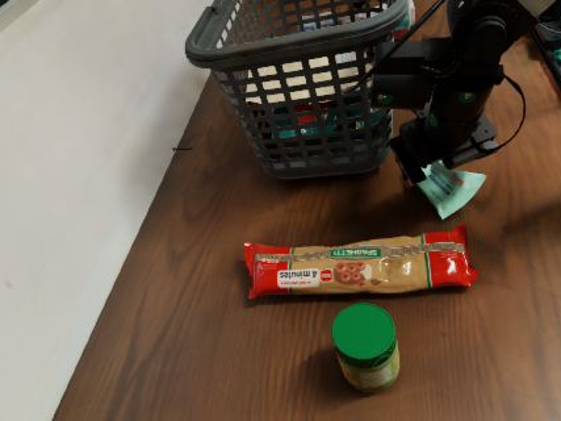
> Depth reading at the small jar at pixel <385, 372> (cm)? Answer in a sentence.
The small jar at pixel <385, 372> sits about 47.6 cm away.
> Which is nearer to the camera, would you say: pixel <238, 275> or pixel <463, 59>? Answer in a sentence.
The closer one is pixel <463, 59>.
> depth from camera for the grey plastic basket at pixel <288, 150>
I need it in cm. Answer in a sentence.
It's 71.4 cm away.
> i need the depth for pixel <271, 219>
I need it in cm. Tell me briefly.
About 74.1 cm.
> What's the range from the camera to pixel <382, 262> (cm)? Tell me briefly.
Around 58.9 cm.
> please estimate depth for pixel <478, 209>
I need it in cm. Tell me briefly.
About 64.9 cm.
